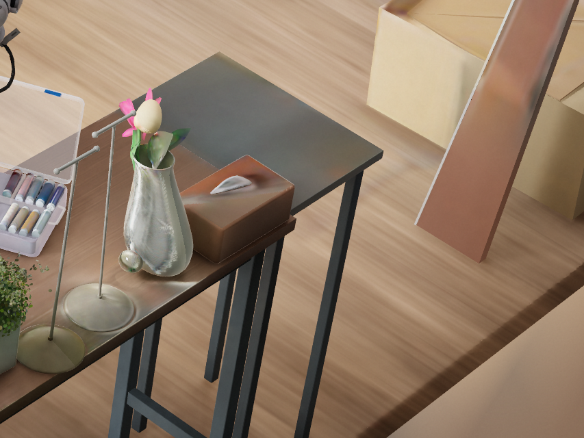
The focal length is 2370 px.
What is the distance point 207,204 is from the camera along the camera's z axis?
12.797 ft

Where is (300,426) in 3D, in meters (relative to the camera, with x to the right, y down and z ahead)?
(0.016, 0.404, 4.618)

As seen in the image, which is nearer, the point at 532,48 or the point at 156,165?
the point at 156,165

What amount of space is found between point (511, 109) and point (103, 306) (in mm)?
1439

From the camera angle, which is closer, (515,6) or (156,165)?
(156,165)

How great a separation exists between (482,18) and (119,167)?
1.541 meters

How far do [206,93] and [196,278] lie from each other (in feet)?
1.730

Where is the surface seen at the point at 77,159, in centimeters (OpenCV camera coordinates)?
(-31.3, -8.7, 345.5)

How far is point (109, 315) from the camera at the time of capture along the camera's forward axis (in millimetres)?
3746

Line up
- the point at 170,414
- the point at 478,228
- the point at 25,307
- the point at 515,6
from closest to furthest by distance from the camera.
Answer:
the point at 25,307 → the point at 170,414 → the point at 515,6 → the point at 478,228

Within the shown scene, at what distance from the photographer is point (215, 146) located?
13.663 ft

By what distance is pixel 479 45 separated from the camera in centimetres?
528.9

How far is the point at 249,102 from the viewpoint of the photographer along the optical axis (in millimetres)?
4283

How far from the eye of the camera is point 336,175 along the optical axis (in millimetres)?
4150

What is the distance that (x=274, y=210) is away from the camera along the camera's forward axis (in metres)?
3.959

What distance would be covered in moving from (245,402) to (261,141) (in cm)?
49.6

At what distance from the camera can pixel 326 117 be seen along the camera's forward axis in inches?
168.56
